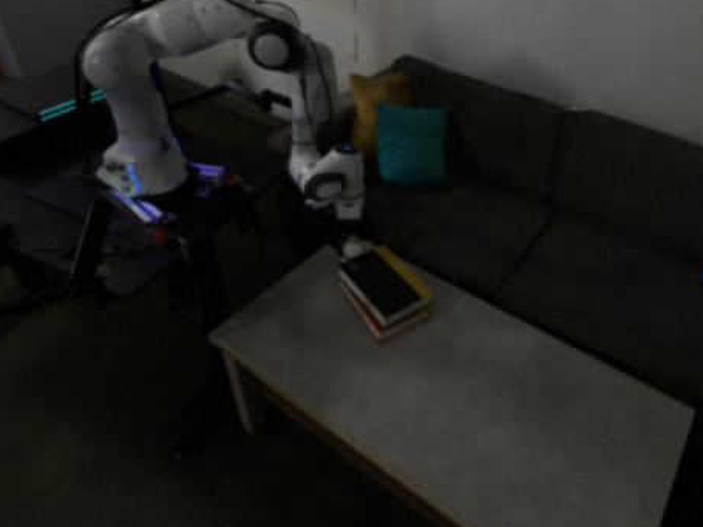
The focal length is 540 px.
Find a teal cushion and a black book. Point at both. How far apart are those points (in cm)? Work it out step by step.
Teal cushion: pixel (411, 146), depth: about 196.6 cm
Black book: pixel (391, 285), depth: about 148.6 cm
Gap in the image plane: about 43.1 cm
Depth gap = 196.6 - 148.6 = 48.0 cm
Total distance = sqrt(gap in the image plane^2 + depth gap^2) = sqrt(43.1^2 + 48.0^2) = 64.5 cm
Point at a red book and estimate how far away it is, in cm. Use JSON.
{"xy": [379, 334], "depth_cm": 142.4}
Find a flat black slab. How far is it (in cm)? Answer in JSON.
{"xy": [47, 95], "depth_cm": 159.2}
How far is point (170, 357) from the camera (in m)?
1.902
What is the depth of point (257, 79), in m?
3.125
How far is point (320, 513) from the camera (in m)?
1.506
